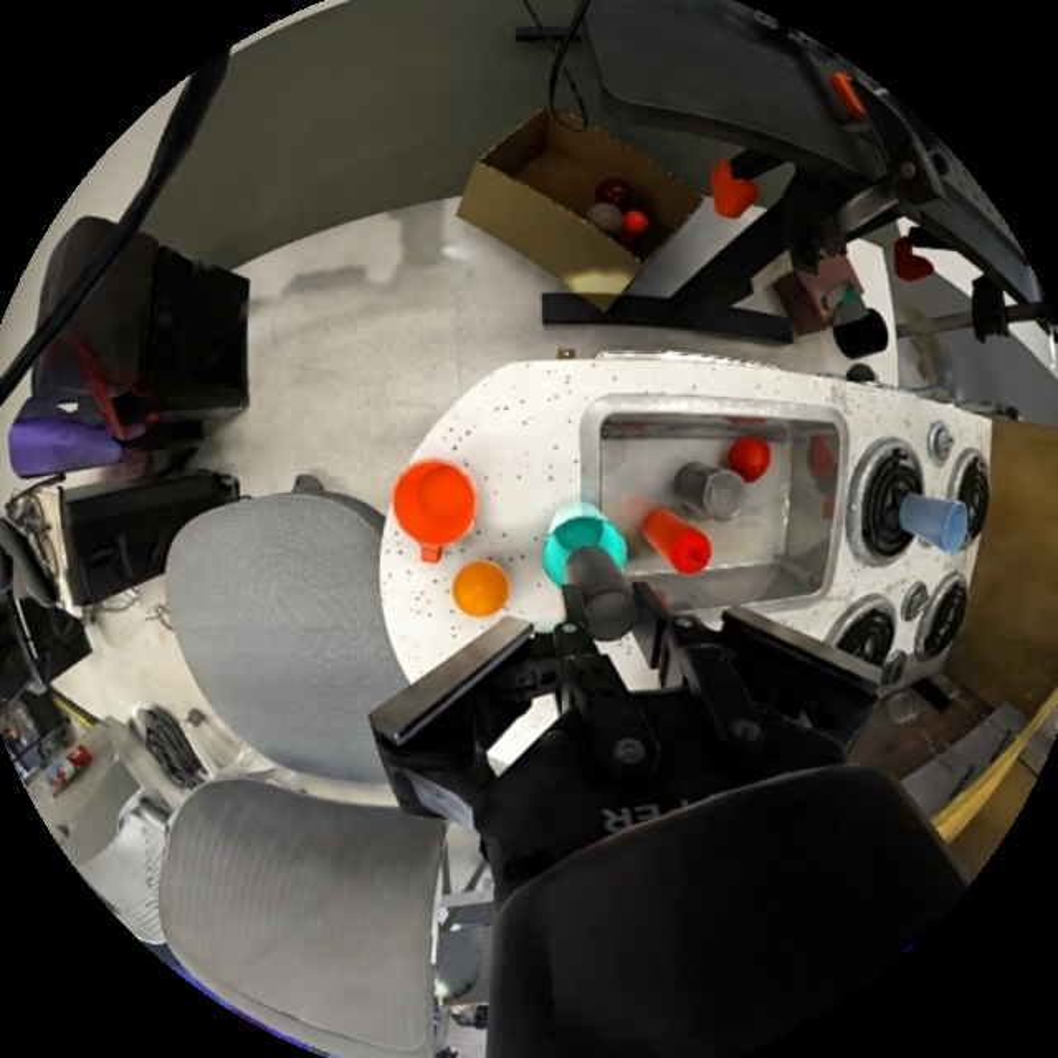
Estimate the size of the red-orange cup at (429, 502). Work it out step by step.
Physical size ≈ 5.7 cm
Edge pixels: (400, 474), (464, 535)
Apparent size = √((464 - 400)² + (535 - 474)²) = 88 px
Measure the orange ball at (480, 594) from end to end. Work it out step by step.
Physical size ≈ 4.0 cm
Edge pixels: (480, 560), (480, 617)
Apparent size = 617 - 560 = 57 px
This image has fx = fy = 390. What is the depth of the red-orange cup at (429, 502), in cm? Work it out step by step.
Depth = focal length · physical size / apparent size = 390 · 5.7 / 88 = 25.3 cm
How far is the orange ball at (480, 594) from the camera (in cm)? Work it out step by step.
Depth = focal length · physical size / apparent size = 390 · 4.0 / 57 = 27.4 cm
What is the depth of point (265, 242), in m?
0.667
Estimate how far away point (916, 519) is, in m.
0.234
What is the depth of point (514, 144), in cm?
52.6
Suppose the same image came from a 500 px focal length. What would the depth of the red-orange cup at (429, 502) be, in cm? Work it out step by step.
Depth = focal length · physical size / apparent size = 500 · 5.7 / 88 = 32.4 cm
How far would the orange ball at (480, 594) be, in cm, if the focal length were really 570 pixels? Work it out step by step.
Depth = focal length · physical size / apparent size = 570 · 4.0 / 57 = 40.0 cm
